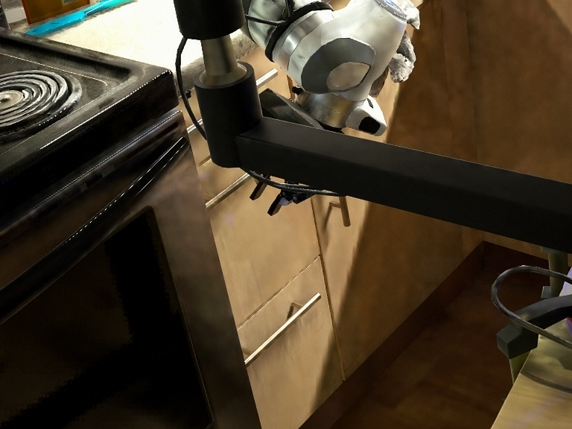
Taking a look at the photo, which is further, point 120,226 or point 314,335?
point 314,335

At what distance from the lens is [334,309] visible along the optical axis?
72.95 inches

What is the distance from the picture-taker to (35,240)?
44.60 inches

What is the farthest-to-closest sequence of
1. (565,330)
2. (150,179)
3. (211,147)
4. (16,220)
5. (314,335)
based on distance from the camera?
(314,335) > (150,179) > (16,220) > (565,330) > (211,147)

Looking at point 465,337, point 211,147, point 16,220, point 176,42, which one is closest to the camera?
point 211,147

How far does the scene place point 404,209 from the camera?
55.4 cm

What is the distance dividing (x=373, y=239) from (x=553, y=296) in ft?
2.740

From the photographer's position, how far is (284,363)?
1.773 m

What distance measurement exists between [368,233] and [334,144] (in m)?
1.304

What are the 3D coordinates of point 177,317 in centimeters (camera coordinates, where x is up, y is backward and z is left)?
(-13.3, -134.3, 13.9)

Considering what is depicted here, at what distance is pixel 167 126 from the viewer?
4.088ft

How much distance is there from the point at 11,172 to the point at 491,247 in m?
1.397

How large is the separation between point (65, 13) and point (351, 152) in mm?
1150

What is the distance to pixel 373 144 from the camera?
571mm

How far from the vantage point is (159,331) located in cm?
132.3

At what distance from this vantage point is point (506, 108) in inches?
78.80

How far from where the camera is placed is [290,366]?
179.2cm

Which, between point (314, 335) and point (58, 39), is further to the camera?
point (314, 335)

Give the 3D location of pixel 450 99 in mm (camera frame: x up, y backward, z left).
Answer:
(218, -1977, -311)

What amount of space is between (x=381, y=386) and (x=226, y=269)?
23.61 inches

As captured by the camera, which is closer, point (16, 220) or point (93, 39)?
point (16, 220)

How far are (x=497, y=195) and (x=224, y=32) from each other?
0.176 meters

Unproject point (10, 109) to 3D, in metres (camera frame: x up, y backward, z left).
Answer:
(0.122, -1.210, 0.319)
